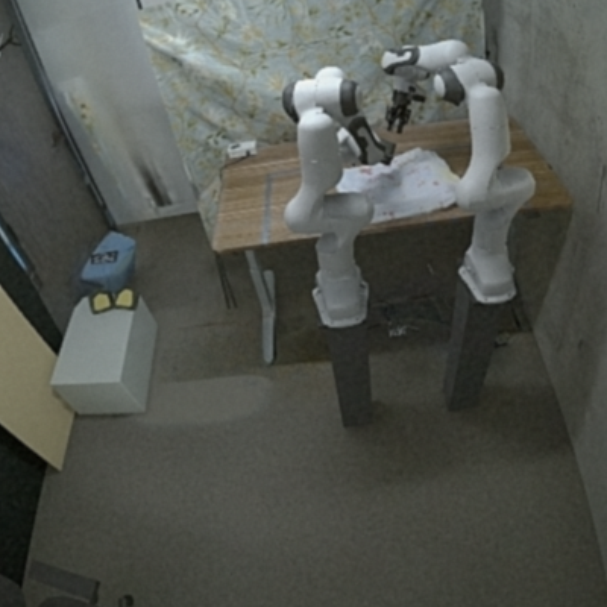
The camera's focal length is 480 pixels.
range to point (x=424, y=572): 1.73 m
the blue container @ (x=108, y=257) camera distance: 2.70 m
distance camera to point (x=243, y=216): 1.97 m
